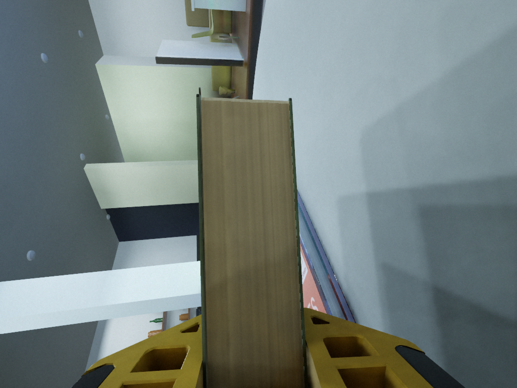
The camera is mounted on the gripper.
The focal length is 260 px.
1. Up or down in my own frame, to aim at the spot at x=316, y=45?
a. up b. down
a
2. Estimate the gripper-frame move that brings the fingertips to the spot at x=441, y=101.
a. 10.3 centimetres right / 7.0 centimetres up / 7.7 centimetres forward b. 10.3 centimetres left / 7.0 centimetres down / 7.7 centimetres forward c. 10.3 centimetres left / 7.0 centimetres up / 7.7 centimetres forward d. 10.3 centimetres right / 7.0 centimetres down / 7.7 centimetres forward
a
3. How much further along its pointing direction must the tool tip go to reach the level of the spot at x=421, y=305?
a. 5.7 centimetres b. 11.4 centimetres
a
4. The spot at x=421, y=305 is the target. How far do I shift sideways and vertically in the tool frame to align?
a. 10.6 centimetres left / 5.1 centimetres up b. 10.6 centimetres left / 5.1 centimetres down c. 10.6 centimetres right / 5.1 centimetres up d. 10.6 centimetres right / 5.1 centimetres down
d
